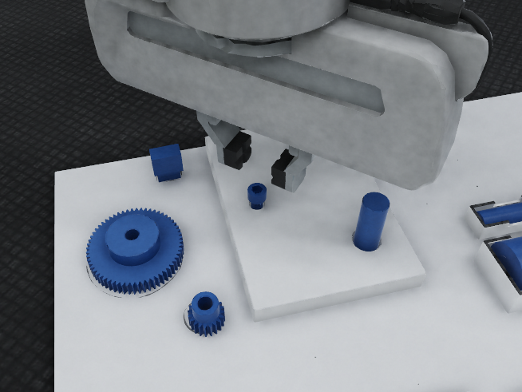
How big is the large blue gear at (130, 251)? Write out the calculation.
Actual span ≈ 6.0 cm
Edges: (87, 259), (183, 243)
Apparent span = √((183 - 87)² + (259 - 243)²) = 97 px
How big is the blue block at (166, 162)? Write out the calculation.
Actual span ≈ 2.1 cm
Edges: (152, 166), (181, 160)
Apparent span = √((181 - 152)² + (166 - 160)²) = 30 px
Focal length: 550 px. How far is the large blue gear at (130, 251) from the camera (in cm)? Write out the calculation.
Distance = focal length × actual span / apparent span = 550 × 6.0 / 97 = 34.0 cm
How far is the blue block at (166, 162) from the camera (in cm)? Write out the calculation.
Distance = focal length × actual span / apparent span = 550 × 2.1 / 30 = 38.5 cm
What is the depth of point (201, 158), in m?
0.408
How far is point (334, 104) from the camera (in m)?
0.248
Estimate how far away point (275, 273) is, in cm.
32.0
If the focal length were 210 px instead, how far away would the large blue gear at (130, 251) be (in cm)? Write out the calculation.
Distance = focal length × actual span / apparent span = 210 × 6.0 / 97 = 13.0 cm
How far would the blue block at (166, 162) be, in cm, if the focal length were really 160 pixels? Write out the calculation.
Distance = focal length × actual span / apparent span = 160 × 2.1 / 30 = 11.2 cm
